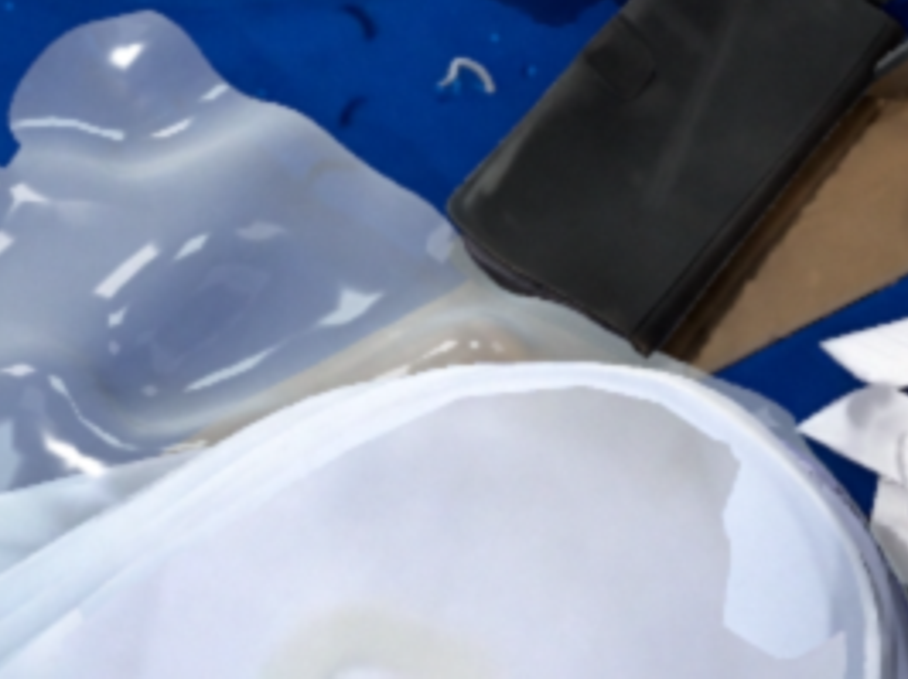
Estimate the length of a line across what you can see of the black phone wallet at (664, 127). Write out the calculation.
Real size ≈ 8.3 cm
Edge pixels: (577, 57), (767, 209)
Size in pixels = √((767 − 577)² + (209 − 57)²) = 243 px
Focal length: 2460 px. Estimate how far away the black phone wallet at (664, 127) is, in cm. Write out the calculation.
Distance = focal length × real size ÷ size in pixels = 2460 × 8.3 ÷ 243 = 84.0 cm
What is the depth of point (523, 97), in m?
0.881
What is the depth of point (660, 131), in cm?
83.9
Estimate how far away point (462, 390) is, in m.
0.713
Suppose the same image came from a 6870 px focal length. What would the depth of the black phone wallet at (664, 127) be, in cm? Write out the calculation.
Distance = focal length × real size ÷ size in pixels = 6870 × 8.3 ÷ 243 = 234.7 cm
